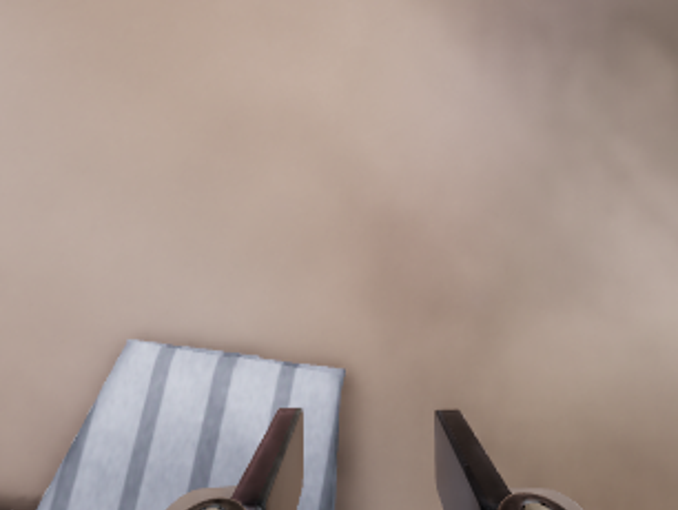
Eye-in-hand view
From the end effector fingertips to point (337, 189) it is 105 mm.
